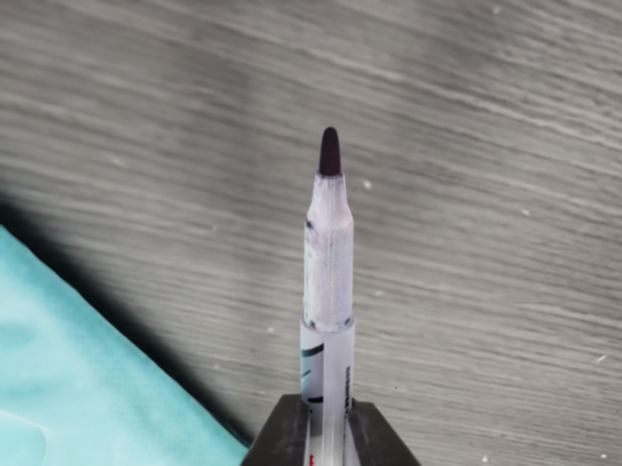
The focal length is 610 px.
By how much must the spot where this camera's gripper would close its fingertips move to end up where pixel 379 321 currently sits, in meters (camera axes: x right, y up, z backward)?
(0.017, 0.006, -0.056)

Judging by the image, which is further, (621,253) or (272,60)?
(621,253)

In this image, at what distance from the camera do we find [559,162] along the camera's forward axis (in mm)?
156

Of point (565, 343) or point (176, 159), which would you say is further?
point (565, 343)

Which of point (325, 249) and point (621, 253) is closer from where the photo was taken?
point (325, 249)

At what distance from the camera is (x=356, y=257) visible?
0.167 metres

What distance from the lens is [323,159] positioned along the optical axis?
9.4 cm

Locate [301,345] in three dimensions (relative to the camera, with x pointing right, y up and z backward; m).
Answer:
(-0.002, -0.021, -0.112)

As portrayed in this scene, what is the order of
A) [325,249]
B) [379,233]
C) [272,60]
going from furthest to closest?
[379,233]
[272,60]
[325,249]

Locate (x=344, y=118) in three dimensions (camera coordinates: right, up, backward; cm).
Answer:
(0.8, 2.7, -14.5)

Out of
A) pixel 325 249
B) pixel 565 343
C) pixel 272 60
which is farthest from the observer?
pixel 565 343

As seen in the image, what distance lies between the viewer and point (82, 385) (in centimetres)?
15.1

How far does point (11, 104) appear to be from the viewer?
13.7 cm

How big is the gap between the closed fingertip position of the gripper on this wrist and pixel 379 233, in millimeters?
53

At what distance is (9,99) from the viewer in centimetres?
13.6

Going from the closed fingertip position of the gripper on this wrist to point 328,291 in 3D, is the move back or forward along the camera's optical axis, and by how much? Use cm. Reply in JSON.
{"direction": "back", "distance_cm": 2.1}

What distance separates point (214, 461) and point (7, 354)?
0.065 metres

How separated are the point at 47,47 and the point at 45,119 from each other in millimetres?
17

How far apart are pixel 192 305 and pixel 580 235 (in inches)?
4.31

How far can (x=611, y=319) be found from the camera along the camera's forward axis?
0.187m

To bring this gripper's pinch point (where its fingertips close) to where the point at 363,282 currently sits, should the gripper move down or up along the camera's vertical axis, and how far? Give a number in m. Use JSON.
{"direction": "up", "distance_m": 0.018}

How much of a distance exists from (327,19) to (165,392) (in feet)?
0.347

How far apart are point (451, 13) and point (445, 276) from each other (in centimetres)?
7.2

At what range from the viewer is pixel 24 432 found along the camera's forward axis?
7.04 inches

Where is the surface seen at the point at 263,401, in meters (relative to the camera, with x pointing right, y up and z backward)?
(-0.015, -0.053, -0.193)

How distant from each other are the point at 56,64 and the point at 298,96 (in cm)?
5.3

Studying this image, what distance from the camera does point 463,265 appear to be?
171 mm
